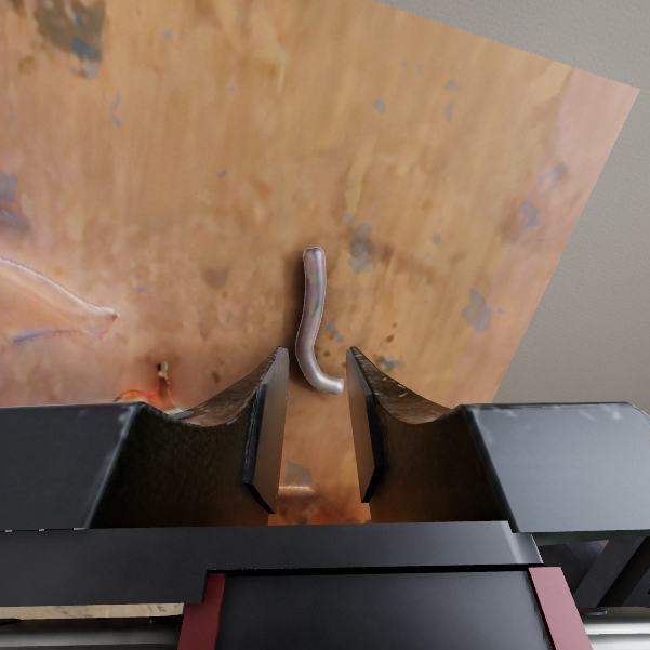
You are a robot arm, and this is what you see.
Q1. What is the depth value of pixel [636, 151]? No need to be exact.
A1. ~0.85 m

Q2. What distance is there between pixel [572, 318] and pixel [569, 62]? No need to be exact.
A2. ~0.68 m

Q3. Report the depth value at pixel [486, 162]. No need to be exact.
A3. ~0.15 m

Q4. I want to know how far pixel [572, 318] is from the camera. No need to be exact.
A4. ~0.98 m

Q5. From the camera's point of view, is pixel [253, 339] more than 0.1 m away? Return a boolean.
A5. True

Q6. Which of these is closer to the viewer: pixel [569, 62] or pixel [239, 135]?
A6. Pixel [239, 135]

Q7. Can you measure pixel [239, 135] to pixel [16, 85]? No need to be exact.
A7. ~0.09 m

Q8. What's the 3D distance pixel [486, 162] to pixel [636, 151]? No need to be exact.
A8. ~1.10 m

